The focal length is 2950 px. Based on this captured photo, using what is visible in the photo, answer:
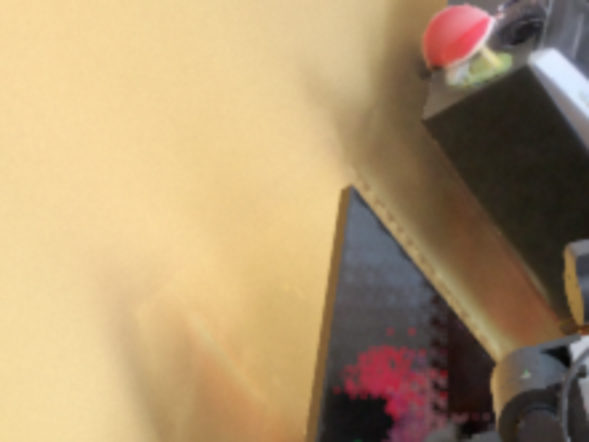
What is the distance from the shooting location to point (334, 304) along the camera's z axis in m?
2.468

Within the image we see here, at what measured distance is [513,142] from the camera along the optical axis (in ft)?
10.447

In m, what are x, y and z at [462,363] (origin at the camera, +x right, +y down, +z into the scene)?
(0.152, 0.129, 2.665)

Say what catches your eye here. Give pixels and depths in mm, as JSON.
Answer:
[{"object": "toadstool ornament", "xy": [462, 30], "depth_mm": 3145}]

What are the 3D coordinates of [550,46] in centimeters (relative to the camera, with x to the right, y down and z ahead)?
(27.4, -18.7, 314.6)

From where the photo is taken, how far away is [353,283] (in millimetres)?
2538

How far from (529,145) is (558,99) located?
0.213 feet

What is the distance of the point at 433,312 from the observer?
2670 mm

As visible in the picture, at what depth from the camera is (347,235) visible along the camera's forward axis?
258.9cm

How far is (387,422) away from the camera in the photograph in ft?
7.992

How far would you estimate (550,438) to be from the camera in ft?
6.743

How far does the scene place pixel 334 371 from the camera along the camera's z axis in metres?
2.396
